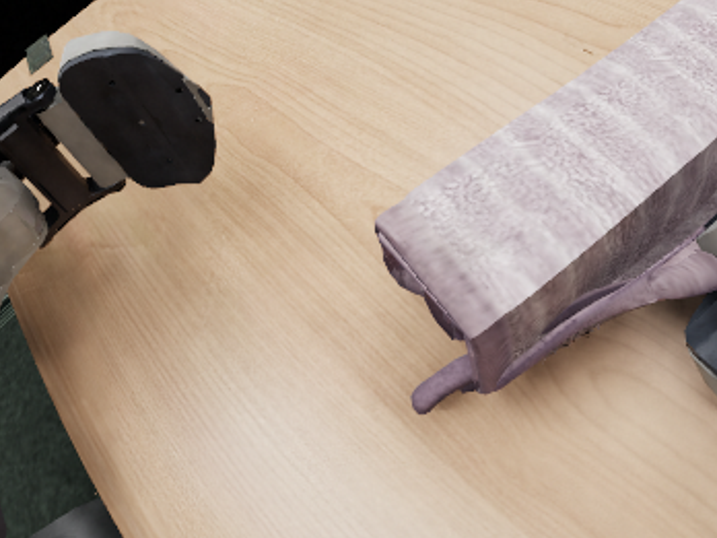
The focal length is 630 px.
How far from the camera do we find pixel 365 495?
171mm

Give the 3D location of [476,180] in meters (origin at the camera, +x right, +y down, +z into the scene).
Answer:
(0.028, -0.021, 0.149)

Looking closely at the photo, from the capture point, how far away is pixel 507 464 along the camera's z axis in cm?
16.3

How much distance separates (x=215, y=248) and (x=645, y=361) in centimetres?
15.7

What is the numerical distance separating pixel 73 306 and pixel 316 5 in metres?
0.189

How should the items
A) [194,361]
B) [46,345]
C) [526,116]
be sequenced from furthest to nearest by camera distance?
[46,345] > [194,361] > [526,116]

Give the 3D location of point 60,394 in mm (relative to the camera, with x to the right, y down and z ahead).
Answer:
(-115, 51, 224)

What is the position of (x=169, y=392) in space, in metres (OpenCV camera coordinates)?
(-0.065, 0.043, 0.210)

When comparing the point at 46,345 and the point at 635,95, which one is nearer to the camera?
the point at 635,95

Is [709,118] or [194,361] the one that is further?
[194,361]

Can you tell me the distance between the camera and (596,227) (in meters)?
0.136

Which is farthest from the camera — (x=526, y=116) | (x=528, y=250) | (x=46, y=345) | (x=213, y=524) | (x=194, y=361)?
(x=46, y=345)

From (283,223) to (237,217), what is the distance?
0.070 feet

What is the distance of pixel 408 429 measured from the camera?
7.00 inches

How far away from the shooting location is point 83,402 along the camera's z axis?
219 millimetres

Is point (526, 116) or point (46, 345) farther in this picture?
point (46, 345)

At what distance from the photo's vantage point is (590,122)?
149mm

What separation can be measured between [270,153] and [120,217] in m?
0.074

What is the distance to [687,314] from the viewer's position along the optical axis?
16.6 centimetres

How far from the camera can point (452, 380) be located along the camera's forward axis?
6.75 inches

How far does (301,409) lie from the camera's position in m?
0.192

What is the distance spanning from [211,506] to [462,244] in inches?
4.46

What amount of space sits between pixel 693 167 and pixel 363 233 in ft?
0.372
